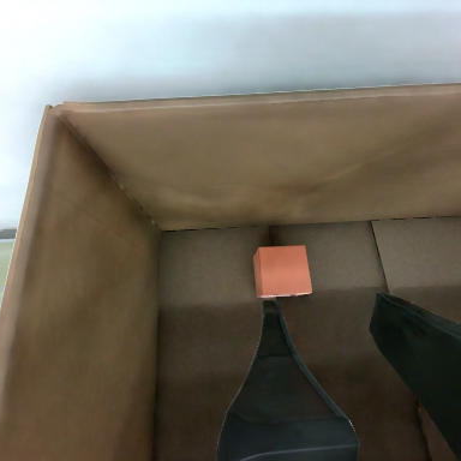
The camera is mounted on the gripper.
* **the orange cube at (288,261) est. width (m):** 0.041
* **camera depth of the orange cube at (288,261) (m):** 0.177
